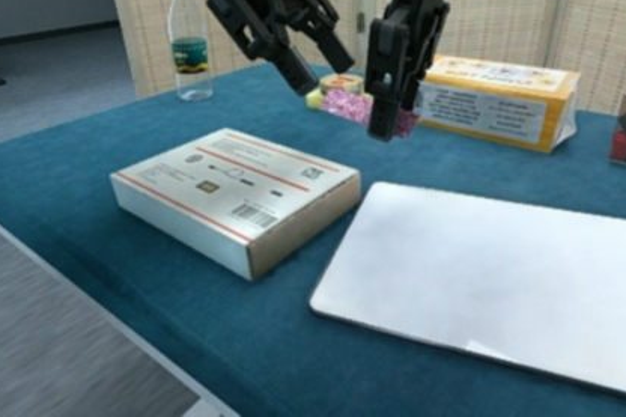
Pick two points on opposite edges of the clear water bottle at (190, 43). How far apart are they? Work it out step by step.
Physical size ≈ 5.8 cm
Edges: (171, 46), (206, 41)
Apparent size = √((206 - 171)² + (46 - 41)²) = 35 px
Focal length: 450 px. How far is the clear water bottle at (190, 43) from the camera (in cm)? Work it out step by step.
Distance = focal length × physical size / apparent size = 450 × 5.8 / 35 = 74.6 cm
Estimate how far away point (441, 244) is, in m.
0.414
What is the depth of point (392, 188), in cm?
50.6
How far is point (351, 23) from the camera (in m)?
1.161
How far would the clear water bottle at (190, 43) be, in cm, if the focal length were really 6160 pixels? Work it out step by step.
Distance = focal length × physical size / apparent size = 6160 × 5.8 / 35 = 1020.8 cm
